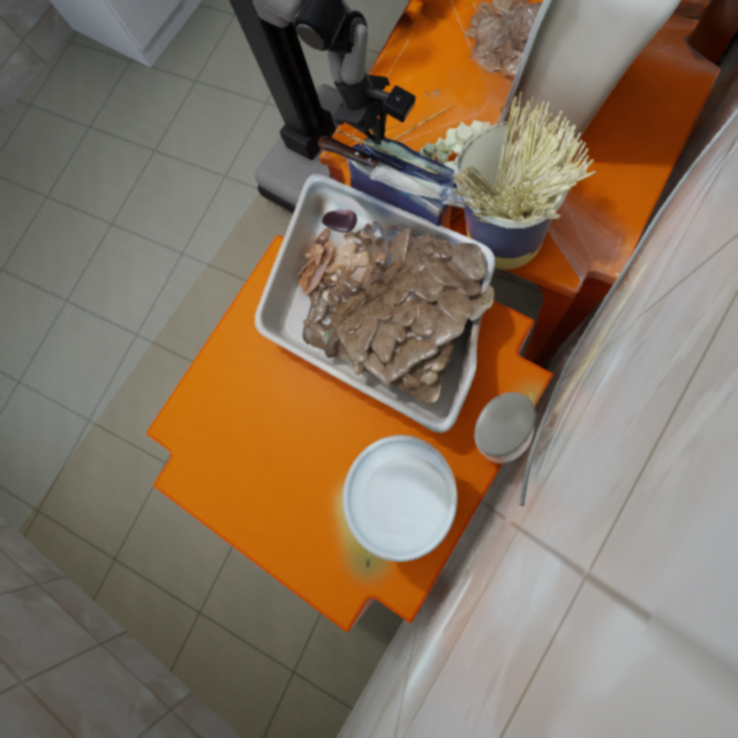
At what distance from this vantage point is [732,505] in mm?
202

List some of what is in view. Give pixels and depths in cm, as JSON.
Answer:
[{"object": "raw meat", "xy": [412, 336], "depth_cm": 89.8}, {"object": "blue rectangular package", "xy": [398, 148], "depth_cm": 95.7}]

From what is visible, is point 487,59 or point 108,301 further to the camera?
point 108,301

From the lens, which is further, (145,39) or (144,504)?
(145,39)

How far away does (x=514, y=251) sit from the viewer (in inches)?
36.05

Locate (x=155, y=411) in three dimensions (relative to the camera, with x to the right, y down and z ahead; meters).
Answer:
(-0.824, 0.162, 1.831)

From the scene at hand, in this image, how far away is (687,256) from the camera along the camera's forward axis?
542 mm

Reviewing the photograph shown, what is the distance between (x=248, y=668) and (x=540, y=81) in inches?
71.68

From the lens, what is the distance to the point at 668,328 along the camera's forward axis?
1.490 feet

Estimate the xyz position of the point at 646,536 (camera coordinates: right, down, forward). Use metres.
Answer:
(0.152, 0.092, 0.261)

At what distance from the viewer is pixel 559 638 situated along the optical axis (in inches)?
11.66

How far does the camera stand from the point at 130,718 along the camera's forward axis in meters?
1.35

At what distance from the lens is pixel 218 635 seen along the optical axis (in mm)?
1614

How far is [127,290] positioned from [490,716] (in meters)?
2.04

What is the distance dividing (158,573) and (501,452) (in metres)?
1.48

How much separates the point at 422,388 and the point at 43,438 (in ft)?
5.65

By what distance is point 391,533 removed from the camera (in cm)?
75.5

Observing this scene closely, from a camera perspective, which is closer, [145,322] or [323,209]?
[323,209]
